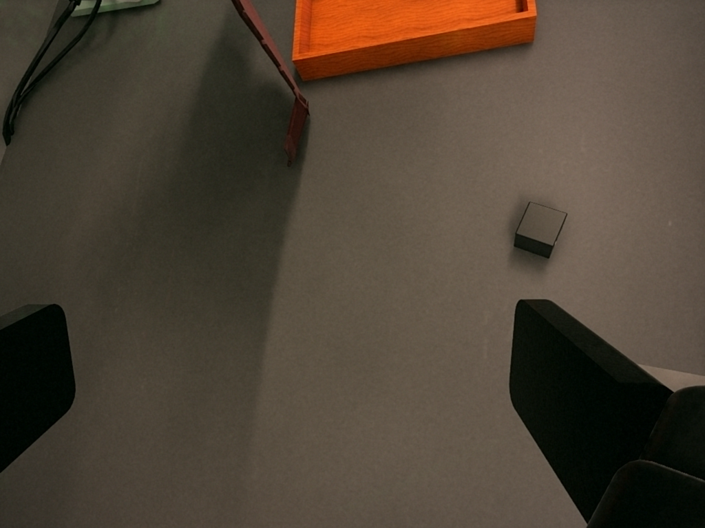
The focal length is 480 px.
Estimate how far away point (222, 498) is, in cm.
49.0
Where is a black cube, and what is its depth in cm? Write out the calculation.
Pixel: (542, 230)
Edge pixels: (530, 252), (547, 207)
Span in the image = sqrt((547 - 530)^2 + (252 - 207)^2) = 48 px
Real span: about 4.9 cm
Distance = focal length * real span / span in the image = 480 * 4.9 / 48 = 49.0 cm
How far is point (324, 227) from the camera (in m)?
0.56
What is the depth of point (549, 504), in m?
0.41
